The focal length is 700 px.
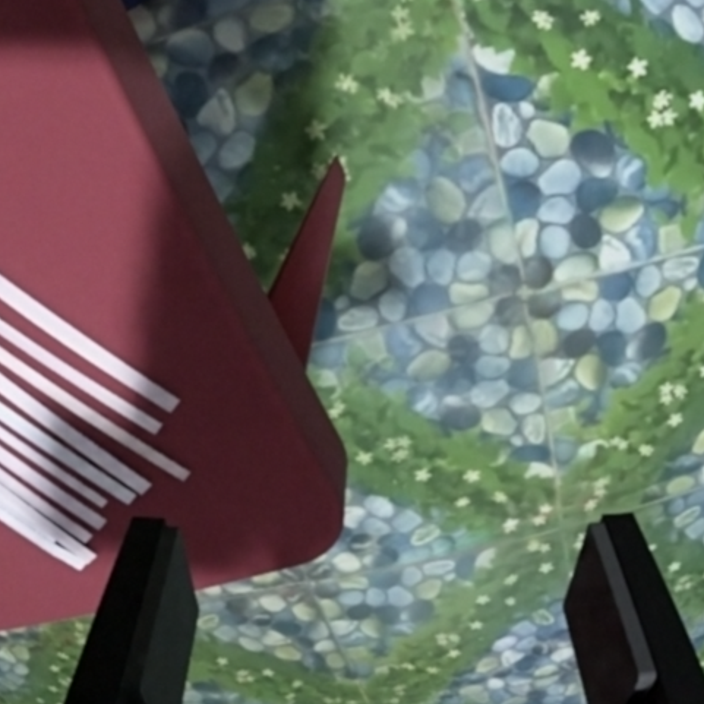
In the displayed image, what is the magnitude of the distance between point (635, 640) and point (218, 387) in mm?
225

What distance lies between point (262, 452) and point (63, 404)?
0.095m

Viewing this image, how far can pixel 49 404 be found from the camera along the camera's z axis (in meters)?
0.306

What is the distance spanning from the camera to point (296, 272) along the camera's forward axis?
435 mm

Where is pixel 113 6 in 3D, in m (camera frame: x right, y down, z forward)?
(-0.099, -0.142, 0.253)

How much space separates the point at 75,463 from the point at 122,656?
0.241 m

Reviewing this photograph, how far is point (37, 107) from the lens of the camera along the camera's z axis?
240mm

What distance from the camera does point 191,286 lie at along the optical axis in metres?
0.276

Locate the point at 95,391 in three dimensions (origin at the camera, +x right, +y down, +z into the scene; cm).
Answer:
(-11.5, 1.8, 30.0)

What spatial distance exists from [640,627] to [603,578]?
0.013 metres

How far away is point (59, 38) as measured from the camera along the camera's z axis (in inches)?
8.95

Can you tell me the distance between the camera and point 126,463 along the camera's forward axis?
1.052 ft

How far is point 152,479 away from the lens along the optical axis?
32.5cm

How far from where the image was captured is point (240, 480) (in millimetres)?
324

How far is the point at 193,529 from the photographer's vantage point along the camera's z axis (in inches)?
13.40

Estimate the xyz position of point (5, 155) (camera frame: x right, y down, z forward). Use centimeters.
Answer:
(-13.9, -7.7, 24.9)
